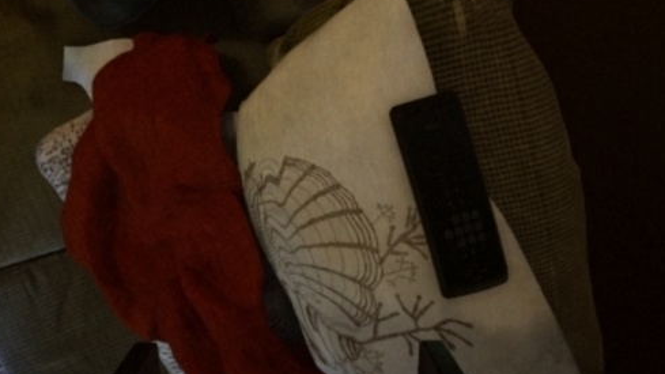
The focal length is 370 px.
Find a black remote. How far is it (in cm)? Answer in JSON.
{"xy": [479, 248], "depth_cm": 28.4}
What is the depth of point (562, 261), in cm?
36.0
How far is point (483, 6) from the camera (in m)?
0.313
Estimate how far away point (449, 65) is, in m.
0.327
